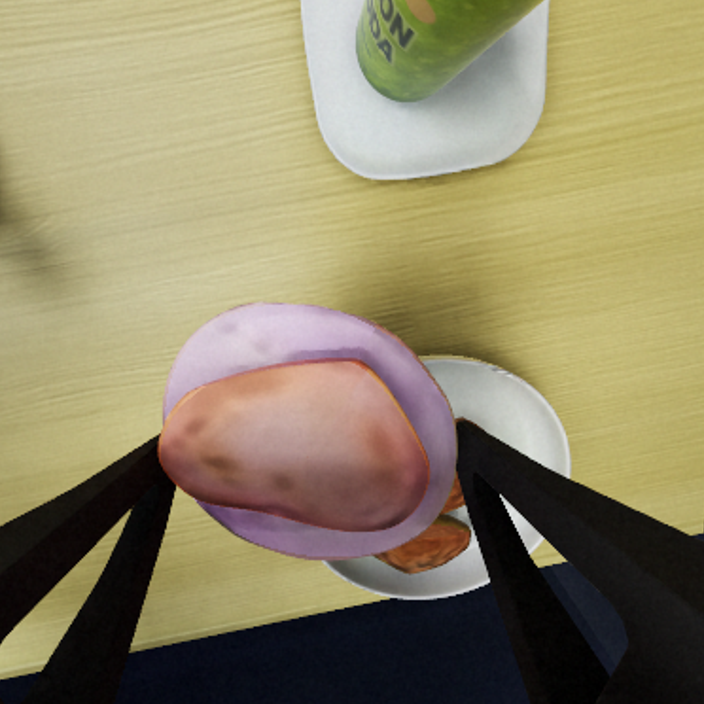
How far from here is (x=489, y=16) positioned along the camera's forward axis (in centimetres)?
11.2

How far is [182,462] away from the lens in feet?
0.323

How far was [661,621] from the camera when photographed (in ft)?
0.181

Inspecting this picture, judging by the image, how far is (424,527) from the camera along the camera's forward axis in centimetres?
13.3

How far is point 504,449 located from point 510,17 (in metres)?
0.140

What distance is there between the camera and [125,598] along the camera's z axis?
87mm

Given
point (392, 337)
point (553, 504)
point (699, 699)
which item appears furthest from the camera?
point (392, 337)

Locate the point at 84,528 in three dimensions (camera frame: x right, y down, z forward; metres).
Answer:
(-0.051, 0.032, 0.070)

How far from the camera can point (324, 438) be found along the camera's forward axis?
99 mm

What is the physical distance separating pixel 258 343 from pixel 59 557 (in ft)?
0.173

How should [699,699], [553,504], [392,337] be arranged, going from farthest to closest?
[392,337], [553,504], [699,699]

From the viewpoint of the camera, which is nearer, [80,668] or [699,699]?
[699,699]

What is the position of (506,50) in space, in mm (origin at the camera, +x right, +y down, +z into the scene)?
(90, -183, 205)

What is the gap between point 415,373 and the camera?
10.2 centimetres

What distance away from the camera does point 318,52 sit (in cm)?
18.9

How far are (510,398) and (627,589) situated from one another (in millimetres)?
246

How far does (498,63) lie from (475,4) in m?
0.129

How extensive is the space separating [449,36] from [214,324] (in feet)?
0.457

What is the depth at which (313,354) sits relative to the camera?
0.095 m

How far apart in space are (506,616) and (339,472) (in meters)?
0.050

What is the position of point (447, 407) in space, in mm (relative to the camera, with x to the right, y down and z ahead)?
(26, 14, 109)

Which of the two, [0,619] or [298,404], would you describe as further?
[298,404]

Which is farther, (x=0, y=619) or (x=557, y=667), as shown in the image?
(x=557, y=667)
